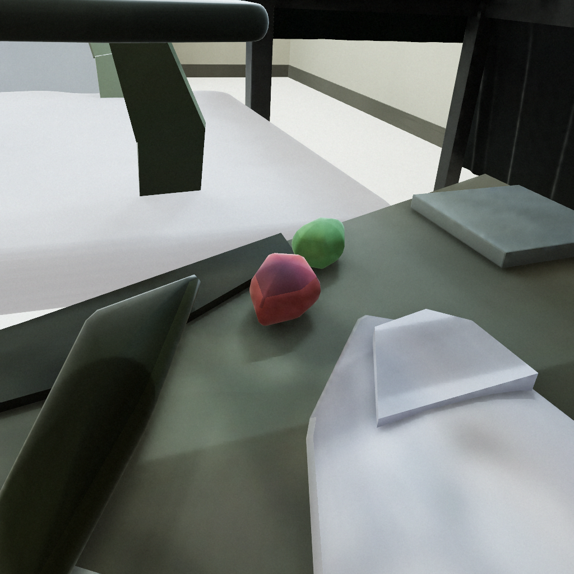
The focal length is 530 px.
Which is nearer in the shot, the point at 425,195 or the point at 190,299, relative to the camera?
the point at 190,299

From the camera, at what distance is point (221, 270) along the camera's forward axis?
31.6 centimetres

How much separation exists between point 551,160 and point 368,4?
585 millimetres

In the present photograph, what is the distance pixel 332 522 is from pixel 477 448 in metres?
0.057

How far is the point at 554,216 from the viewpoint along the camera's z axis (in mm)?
404

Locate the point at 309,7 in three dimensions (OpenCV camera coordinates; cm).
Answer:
(5.0, -63.5, 121.1)

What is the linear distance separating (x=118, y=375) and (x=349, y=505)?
92mm

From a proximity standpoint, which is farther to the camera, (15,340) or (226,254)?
(226,254)

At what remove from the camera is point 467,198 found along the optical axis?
42.8 cm

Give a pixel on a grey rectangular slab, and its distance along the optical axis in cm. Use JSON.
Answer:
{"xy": [526, 222], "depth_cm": 39.0}

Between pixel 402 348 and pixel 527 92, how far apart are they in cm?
135.4

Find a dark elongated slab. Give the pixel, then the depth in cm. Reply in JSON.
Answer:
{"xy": [64, 465], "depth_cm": 15.7}

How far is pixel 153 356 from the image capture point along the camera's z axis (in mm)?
209

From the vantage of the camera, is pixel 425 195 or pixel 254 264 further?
pixel 425 195

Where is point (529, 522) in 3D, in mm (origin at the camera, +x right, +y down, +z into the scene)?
(71, 69, 155)

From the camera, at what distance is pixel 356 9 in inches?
49.25

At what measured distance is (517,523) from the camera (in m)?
0.154

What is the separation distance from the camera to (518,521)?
6.10 inches

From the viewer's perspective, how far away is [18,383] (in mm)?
221
